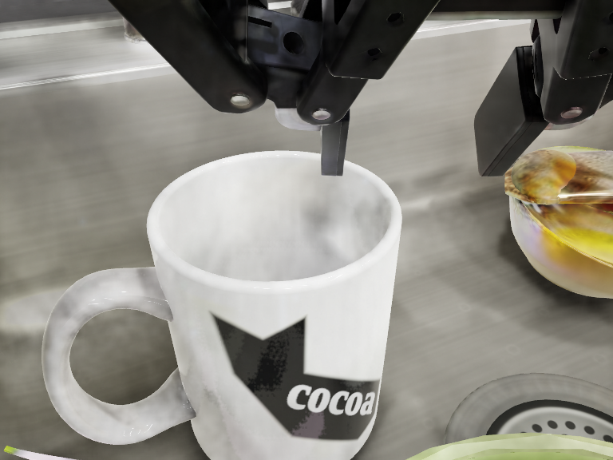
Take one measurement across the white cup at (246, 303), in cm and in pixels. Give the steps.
Real size ≈ 10.5 cm
Edges: (76, 281), (389, 323)
Apparent size = √((389 − 76)² + (323 − 281)²) = 316 px
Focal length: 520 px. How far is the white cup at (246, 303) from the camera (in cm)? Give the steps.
Distance from the camera = focal length × real size / apparent size = 520 × 10.5 / 316 = 17.3 cm
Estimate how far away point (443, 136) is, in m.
0.310
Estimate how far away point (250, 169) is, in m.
0.214
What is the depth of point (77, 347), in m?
0.262
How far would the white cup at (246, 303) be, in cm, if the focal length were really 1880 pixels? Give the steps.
Distance from the camera = focal length × real size / apparent size = 1880 × 10.5 / 316 = 62.5 cm
